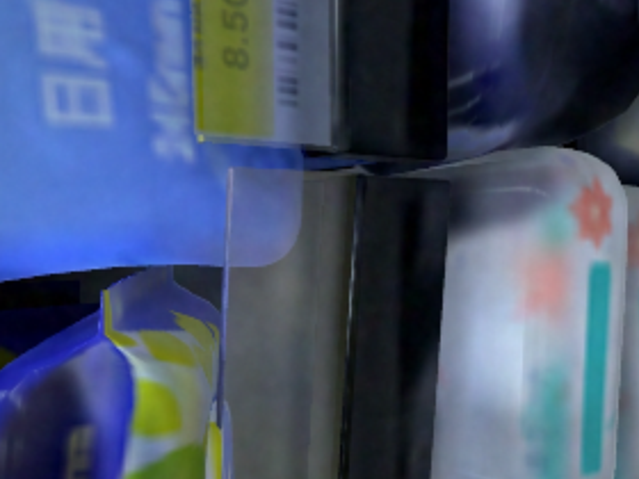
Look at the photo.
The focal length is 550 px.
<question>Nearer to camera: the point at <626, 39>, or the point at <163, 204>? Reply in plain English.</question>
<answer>Of the point at <626, 39> and the point at <163, 204>, nearest the camera position is the point at <163, 204>.</answer>
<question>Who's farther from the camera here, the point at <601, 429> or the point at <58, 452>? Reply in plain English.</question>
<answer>Of the point at <601, 429> and the point at <58, 452>, the one sitting further away is the point at <601, 429>.</answer>
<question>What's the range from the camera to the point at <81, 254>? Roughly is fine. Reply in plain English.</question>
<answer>In camera coordinates, the point at <81, 254> has a depth of 0.12 m.</answer>
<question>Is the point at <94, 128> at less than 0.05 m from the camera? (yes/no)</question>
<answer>no</answer>
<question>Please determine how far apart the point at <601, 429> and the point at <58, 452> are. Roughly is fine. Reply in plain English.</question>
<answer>The real-world distance between the point at <601, 429> and the point at <58, 452> is approximately 0.18 m.</answer>
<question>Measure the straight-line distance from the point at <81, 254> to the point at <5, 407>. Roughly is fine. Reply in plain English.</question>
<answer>A string stretched from the point at <81, 254> to the point at <5, 407> would measure 0.04 m.</answer>
